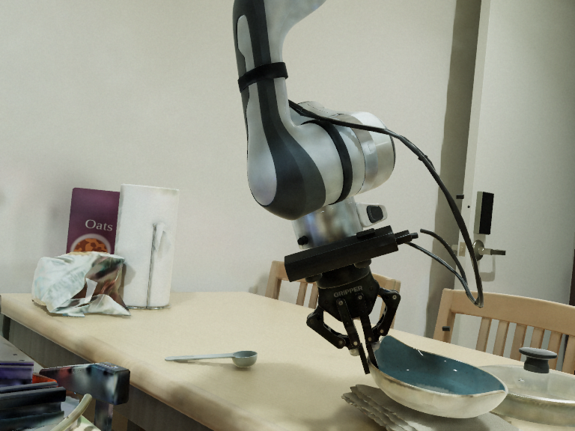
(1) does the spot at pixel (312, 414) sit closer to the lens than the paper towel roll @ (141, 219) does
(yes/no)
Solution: Yes
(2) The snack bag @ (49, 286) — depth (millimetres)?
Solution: 1382 millimeters
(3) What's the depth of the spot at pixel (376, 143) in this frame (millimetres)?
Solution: 740 millimeters
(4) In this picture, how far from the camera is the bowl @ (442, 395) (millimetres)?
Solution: 772 millimeters
